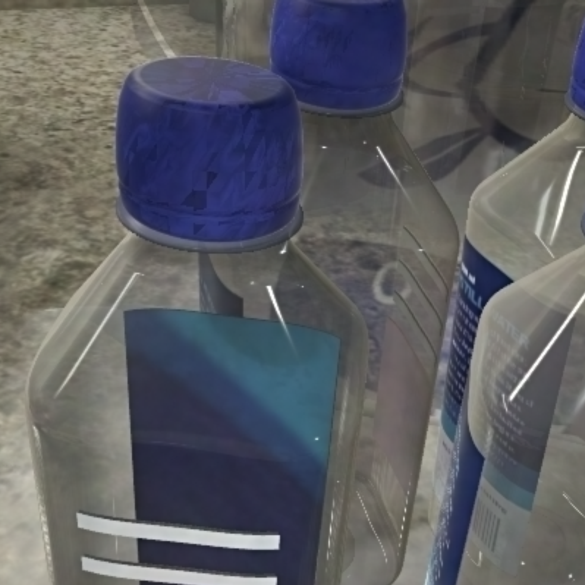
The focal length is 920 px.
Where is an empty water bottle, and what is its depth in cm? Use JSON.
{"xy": [227, 578], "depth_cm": 17.2}
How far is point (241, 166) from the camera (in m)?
0.143
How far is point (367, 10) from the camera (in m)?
0.193
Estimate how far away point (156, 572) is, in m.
0.171
